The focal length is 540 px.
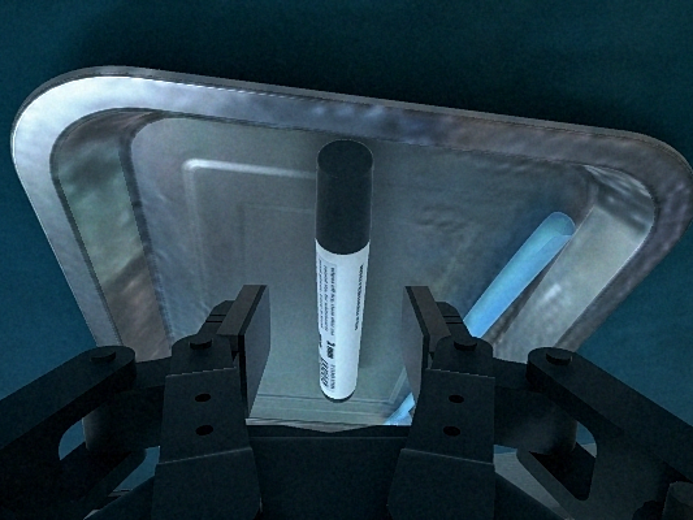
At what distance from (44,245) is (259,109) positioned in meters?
0.115

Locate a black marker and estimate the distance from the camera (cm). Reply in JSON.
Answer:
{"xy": [345, 278], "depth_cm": 17.4}

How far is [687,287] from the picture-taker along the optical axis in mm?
209

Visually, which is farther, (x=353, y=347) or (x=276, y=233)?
(x=353, y=347)

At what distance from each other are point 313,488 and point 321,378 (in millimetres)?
166

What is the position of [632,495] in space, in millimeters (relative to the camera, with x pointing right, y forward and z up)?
(46, 87, -38)

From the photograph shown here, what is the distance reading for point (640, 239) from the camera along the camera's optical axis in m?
0.161

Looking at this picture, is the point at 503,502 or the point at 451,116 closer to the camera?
the point at 503,502

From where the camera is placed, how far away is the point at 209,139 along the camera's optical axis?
0.153 m

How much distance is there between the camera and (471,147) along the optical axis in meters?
0.132

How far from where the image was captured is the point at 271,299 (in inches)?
8.50

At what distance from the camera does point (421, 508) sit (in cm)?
6.0

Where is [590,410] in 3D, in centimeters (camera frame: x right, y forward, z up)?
(4.3, 9.4, -2.6)

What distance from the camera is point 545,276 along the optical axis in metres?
0.199

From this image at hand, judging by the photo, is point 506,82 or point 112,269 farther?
point 112,269

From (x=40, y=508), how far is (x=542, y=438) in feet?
0.307

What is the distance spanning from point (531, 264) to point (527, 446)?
0.081m

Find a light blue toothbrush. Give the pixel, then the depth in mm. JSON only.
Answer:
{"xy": [525, 263], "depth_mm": 180}

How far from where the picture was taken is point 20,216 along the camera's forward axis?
0.595 ft
